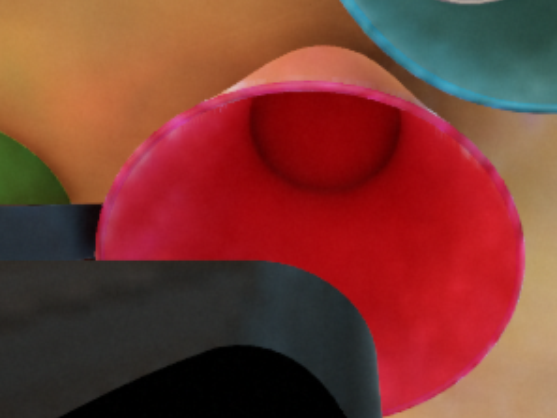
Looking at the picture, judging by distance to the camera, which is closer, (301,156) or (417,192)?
(417,192)

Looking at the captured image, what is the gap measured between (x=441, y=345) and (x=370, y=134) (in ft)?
0.250

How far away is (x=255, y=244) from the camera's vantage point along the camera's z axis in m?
0.140

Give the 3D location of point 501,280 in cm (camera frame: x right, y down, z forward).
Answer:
(4.3, 1.4, 8.7)

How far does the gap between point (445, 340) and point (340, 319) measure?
9.1 centimetres

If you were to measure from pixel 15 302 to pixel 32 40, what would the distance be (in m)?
0.158

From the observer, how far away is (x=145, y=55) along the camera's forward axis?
0.153 m

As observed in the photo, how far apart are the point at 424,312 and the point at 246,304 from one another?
0.329 ft

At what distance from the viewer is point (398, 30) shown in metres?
0.070

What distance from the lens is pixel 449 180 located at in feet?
0.358

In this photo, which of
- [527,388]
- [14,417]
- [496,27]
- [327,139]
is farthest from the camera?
[527,388]

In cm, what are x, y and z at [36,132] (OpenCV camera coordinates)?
(-8.1, -2.7, 17.2)

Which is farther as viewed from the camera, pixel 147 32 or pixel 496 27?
pixel 147 32

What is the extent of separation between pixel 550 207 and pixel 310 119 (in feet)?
0.314

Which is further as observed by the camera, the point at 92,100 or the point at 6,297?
the point at 92,100

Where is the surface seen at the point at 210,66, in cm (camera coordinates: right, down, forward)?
(-2.1, -4.6, 15.2)

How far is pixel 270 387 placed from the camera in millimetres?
26

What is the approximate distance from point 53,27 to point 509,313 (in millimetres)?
151

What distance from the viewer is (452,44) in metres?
0.080

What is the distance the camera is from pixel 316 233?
0.152 m

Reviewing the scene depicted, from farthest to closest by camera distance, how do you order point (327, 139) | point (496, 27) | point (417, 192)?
point (327, 139) → point (417, 192) → point (496, 27)

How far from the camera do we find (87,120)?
168 millimetres

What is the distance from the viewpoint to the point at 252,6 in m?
0.141
